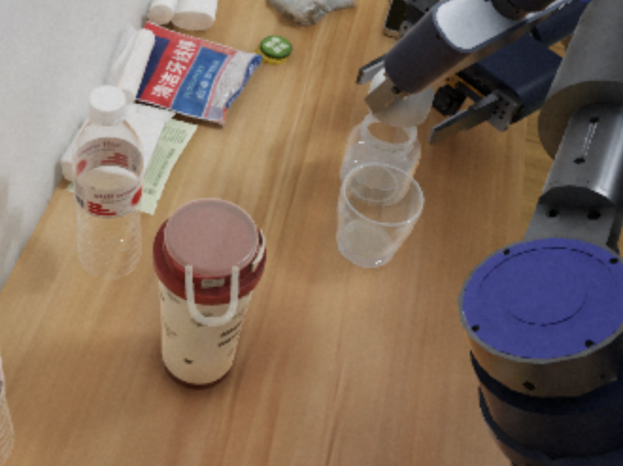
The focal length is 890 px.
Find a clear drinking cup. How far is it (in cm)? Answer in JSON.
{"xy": [389, 206], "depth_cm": 89.9}
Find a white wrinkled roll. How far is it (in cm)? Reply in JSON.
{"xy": [123, 70], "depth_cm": 101.2}
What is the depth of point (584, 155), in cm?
42.1
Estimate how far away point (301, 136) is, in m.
1.006
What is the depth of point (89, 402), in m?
0.768
